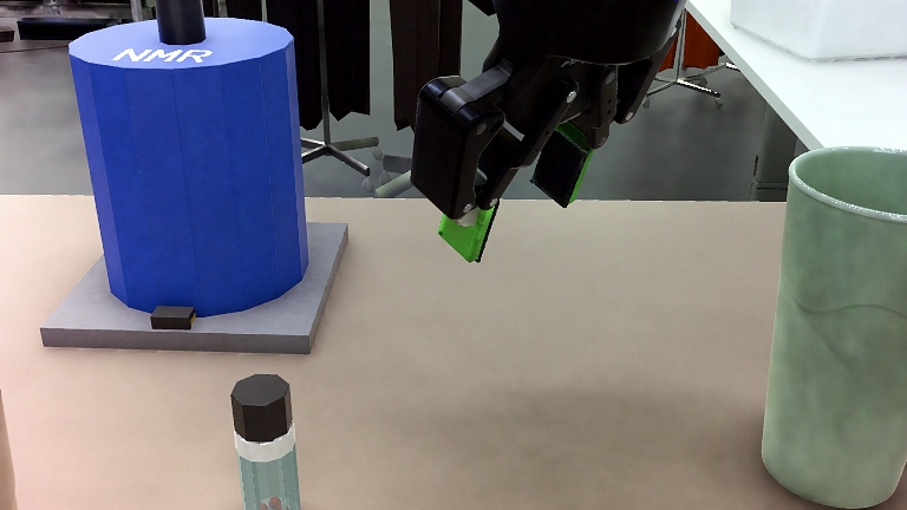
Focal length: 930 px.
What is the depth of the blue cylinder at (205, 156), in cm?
56.8
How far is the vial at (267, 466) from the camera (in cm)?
42.6
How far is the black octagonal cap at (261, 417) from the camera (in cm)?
42.4
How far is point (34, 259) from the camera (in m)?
0.696
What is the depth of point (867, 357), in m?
0.413
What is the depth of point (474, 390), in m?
0.547
